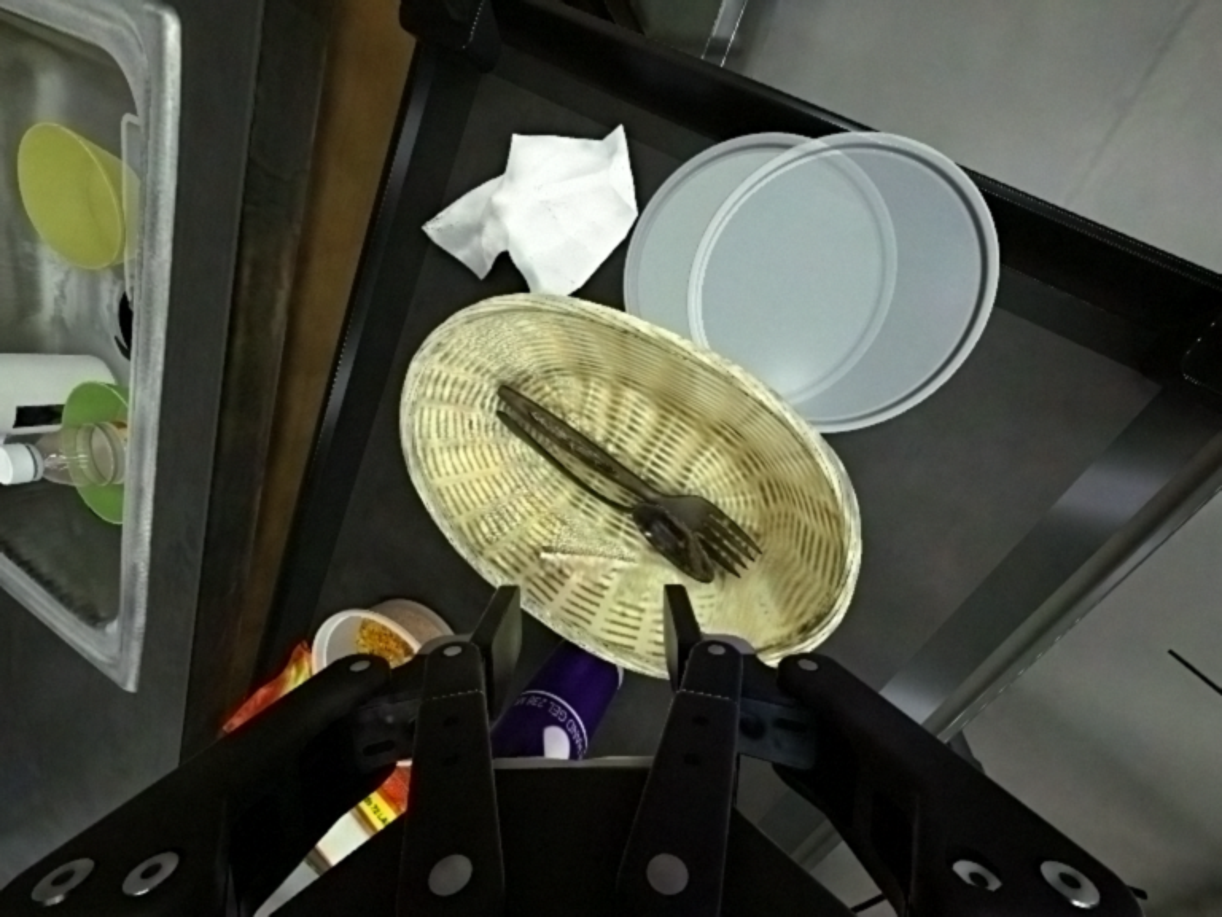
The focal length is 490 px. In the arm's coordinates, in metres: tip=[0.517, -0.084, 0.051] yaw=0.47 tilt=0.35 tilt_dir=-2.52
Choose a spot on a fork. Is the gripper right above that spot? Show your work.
Fork: pixel (689, 515)
Going straight down, the gripper lands at: (667, 513)
Error right in the picture ≈ 0.008 m
Error up in the picture ≈ -0.004 m
Picture right, in the arm's axes = (cos(yaw), sin(yaw)) = (cos(0.47), sin(0.47)) = (0.892, 0.453)
Picture up, in the arm's axes = (-sin(yaw), cos(yaw)) = (-0.453, 0.892)
Move = error right · picture right + error up · picture up = 0.008 · (0.892, 0.453) + (-0.004) · (-0.453, 0.892) = (0.009, 0.000) m
Target = tip + move = (0.517, -0.084) + (0.009, 0.000) = (0.526, -0.084) m
Length of the move = √(0.009² + 0.000²) = 0.009 m
Lined up (within 0.02 m)? 0.009 < 0.02, so yes
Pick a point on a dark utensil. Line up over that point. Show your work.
Dark utensil: pixel (672, 529)
Going straight down, the gripper lands at: (667, 513)
Error right in the picture ≈ -0.001 m
Error up in the picture ≈ -0.012 m
Picture right, in the arm's axes = (cos(yaw), sin(yaw)) = (cos(0.47), sin(0.47)) = (0.892, 0.453)
Picture up, in the arm's axes = (-sin(yaw), cos(yaw)) = (-0.453, 0.892)
Move = error right · picture right + error up · picture up = -0.001 · (0.892, 0.453) + (-0.012) · (-0.453, 0.892) = (0.005, -0.011) m
Target = tip + move = (0.517, -0.084) + (0.005, -0.011) = (0.522, -0.095) m
Length of the move = √(0.005² + (-0.011)²) = 0.012 m
Lined up before moving (within 0.02 m)? 0.012 < 0.02, so yes
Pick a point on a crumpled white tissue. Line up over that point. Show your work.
Crumpled white tissue: pixel (544, 233)
Going straight down, the gripper lands at: (667, 513)
Error right in the picture ≈ -0.070 m
Error up in the picture ≈ 0.143 m
Picture right, in the arm's axes = (cos(yaw), sin(yaw)) = (cos(0.47), sin(0.47)) = (0.892, 0.453)
Picture up, in the arm's axes = (-sin(yaw), cos(yaw)) = (-0.453, 0.892)
Move = error right · picture right + error up · picture up = -0.070 · (0.892, 0.453) + 0.143 · (-0.453, 0.892) = (-0.127, 0.096) m
Target = tip + move = (0.517, -0.084) + (-0.127, 0.096) = (0.390, 0.012) m
Length of the move = √((-0.127)² + 0.096²) = 0.159 m
Lined up before moving (within 0.02 m)? 0.159 ≥ 0.02, so no
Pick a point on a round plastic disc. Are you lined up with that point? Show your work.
Round plastic disc: pixel (890, 261)
Going straight down, the gripper lands at: (667, 513)
Error right in the picture ≈ 0.090 m
Error up in the picture ≈ 0.118 m
Picture right, in the arm's axes = (cos(yaw), sin(yaw)) = (cos(0.47), sin(0.47)) = (0.892, 0.453)
Picture up, in the arm's axes = (-sin(yaw), cos(yaw)) = (-0.453, 0.892)
Move = error right · picture right + error up · picture up = 0.090 · (0.892, 0.453) + 0.118 · (-0.453, 0.892) = (0.027, 0.146) m
Target = tip + move = (0.517, -0.084) + (0.027, 0.146) = (0.544, 0.062) m
Length of the move = √(0.027² + 0.146²) = 0.148 m
Lined up (within 0.02 m)? 0.148 ≥ 0.02, so no
